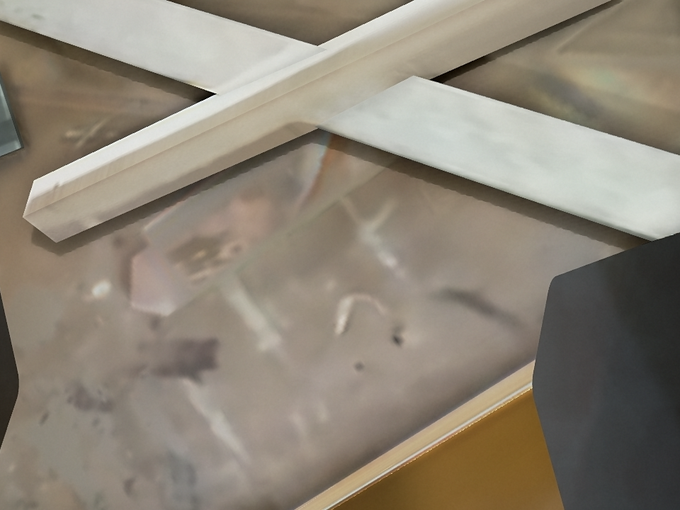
the pale wood strip at (x=469, y=27) range from camera (cm) = 25.3
point (x=207, y=340) depth estimate (cm) = 30.3
point (x=624, y=52) depth (from camera) (cm) = 25.2
